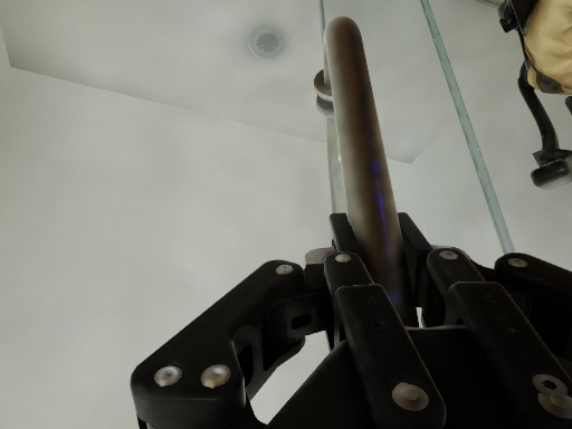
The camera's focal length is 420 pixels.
What margin of depth does the spot at column 533, row 302 have over the spot at column 544, row 420, in cm? Leave out the unit. 6.0
From the spot at column 533, row 302, how far is the spot at column 440, row 263, in cm? Leave out the unit. 3.3
How far does the spot at column 371, row 137 lie from the point of view of this shot, in cm? Leave out the unit. 17.0
depth from camera for the spot at column 547, row 139
Use cm. Leave out the unit. 75.8
Estimate the camera's range to the spot at column 440, row 263. Use cm. Leave out the unit. 12.3
